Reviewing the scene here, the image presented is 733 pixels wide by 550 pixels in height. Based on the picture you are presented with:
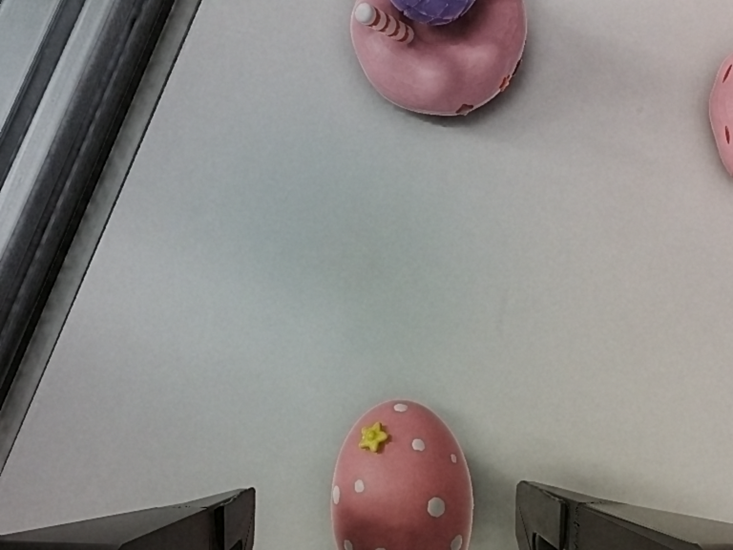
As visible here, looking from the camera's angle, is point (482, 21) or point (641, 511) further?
point (482, 21)

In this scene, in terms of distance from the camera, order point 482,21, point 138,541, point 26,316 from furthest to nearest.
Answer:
point 26,316, point 482,21, point 138,541

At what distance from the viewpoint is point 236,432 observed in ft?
0.65

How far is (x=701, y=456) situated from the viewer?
0.631ft

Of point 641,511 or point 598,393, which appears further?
point 598,393

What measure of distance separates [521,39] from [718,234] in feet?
0.32

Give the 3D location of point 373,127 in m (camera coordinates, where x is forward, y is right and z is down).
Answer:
(0.214, 0.003, -0.055)

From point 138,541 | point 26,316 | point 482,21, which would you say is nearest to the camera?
point 138,541

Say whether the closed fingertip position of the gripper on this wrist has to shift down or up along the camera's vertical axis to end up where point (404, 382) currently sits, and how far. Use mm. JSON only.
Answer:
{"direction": "up", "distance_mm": 21}

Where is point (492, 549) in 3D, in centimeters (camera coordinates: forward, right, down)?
(19.0, 4.2, 9.1)

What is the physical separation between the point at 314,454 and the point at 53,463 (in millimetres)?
91

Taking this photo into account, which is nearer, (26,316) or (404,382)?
(404,382)

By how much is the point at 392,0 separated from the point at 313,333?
0.373 ft

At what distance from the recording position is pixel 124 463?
198mm

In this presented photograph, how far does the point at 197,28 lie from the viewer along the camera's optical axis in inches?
8.75

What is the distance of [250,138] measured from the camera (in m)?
0.21

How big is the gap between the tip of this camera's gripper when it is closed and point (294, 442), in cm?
6.4

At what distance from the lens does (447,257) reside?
20.5 centimetres

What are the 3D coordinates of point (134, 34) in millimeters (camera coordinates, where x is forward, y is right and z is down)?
(229, -93, -96)

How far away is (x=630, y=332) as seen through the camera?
0.20 metres

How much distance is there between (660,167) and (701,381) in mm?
77

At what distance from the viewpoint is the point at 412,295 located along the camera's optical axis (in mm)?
204

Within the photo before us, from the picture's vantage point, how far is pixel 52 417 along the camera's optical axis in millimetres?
201

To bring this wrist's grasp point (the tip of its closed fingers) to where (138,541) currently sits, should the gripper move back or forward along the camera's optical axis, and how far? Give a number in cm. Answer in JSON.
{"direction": "back", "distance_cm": 6.7}

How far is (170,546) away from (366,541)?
6.8 cm

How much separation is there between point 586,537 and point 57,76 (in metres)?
0.22

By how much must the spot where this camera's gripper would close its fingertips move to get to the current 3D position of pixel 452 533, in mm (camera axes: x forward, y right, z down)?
(2, 17, 6)
